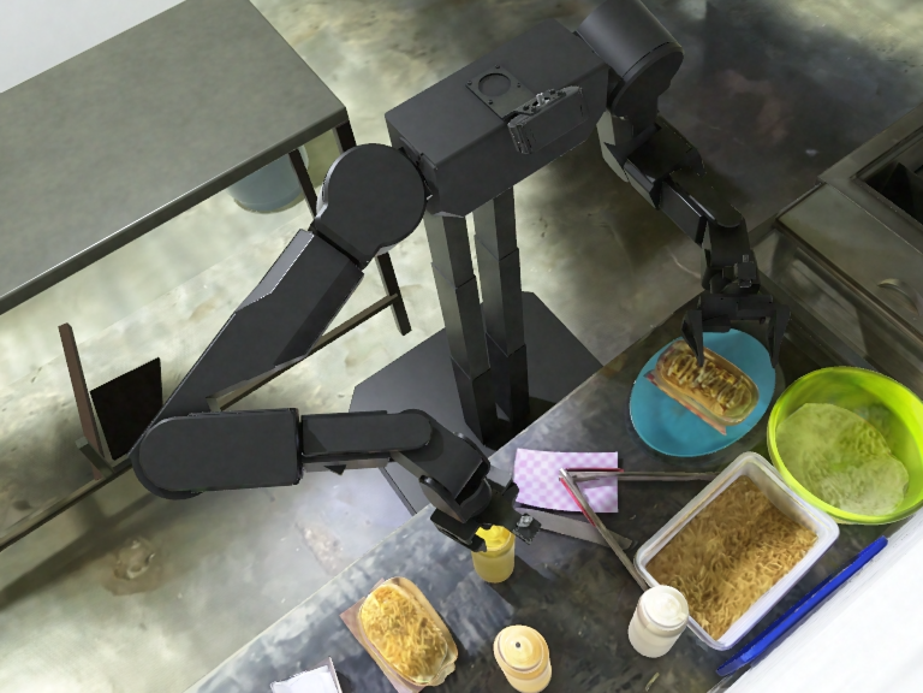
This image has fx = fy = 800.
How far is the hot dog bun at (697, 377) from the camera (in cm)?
128.6
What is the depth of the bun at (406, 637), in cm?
115.9
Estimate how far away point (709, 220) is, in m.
1.256
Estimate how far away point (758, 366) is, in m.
1.371
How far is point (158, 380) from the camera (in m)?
2.265
